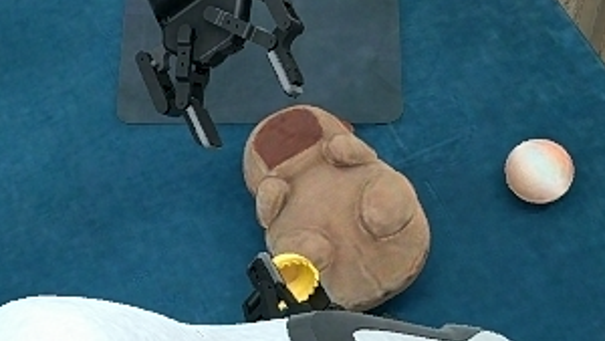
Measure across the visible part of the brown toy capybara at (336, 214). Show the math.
True span ≈ 19.9 cm
Edge pixels: (252, 133), (409, 284)
Span in pixels = √((409 − 252)² + (284 − 133)²) = 218 px
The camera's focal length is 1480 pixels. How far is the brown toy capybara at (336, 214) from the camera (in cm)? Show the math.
Distance from the camera = focal length × true span / span in pixels = 1480 × 19.9 / 218 = 135.1 cm
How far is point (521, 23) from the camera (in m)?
1.556
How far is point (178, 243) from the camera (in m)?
1.433
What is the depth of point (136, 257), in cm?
142.8
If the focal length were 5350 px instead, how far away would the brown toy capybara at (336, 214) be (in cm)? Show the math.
Distance from the camera = focal length × true span / span in pixels = 5350 × 19.9 / 218 = 488.4 cm
